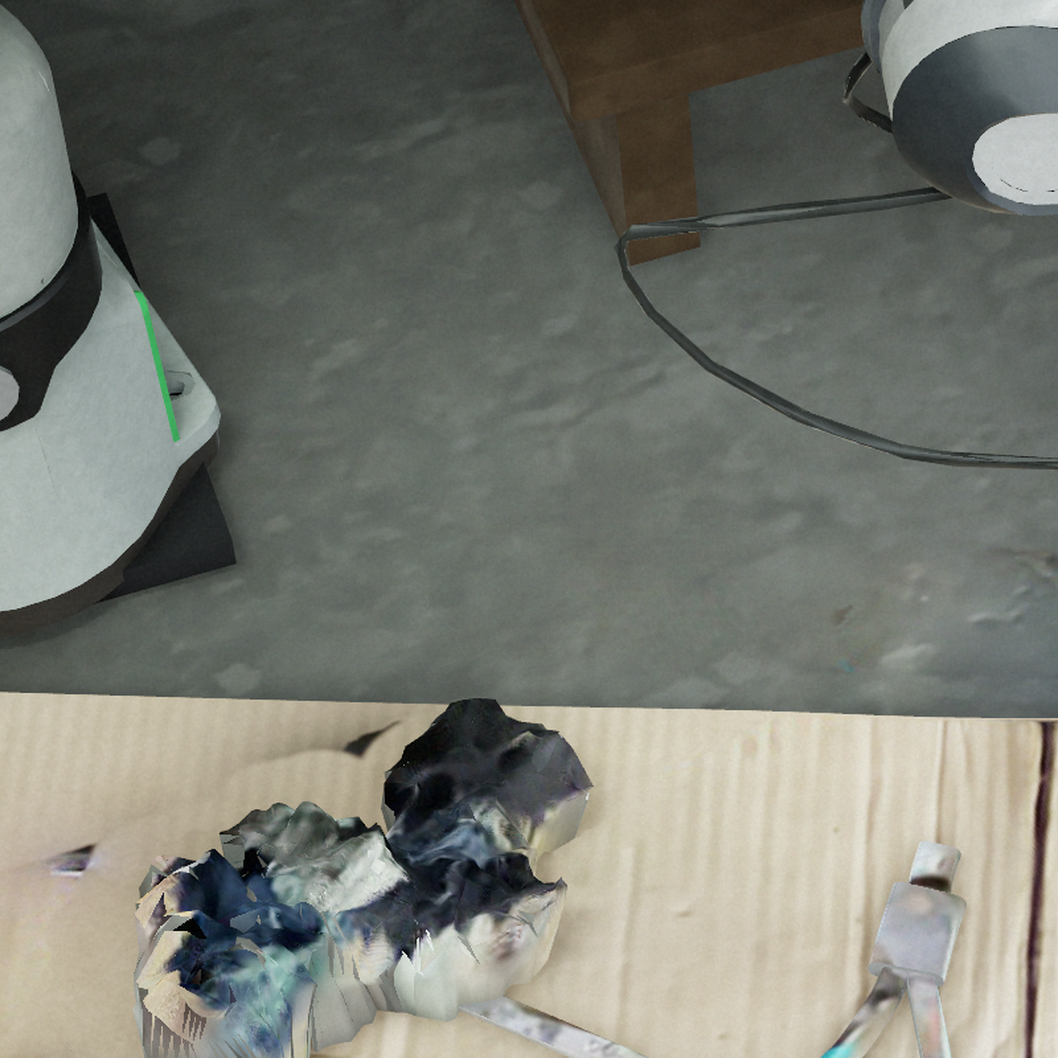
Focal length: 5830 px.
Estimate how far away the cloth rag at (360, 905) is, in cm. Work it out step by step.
Physical size: about 8.9 cm
Endpoints: (306, 801), (418, 1016)
Apparent size = sqrt((418 - 306)^2 + (1016 - 801)^2) = 242 px
Distance = focal length * physical size / apparent size = 5830 * 8.9 / 242 = 214.4 cm
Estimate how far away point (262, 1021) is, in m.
2.059
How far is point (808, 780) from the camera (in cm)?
218.6
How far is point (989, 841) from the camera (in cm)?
216.4
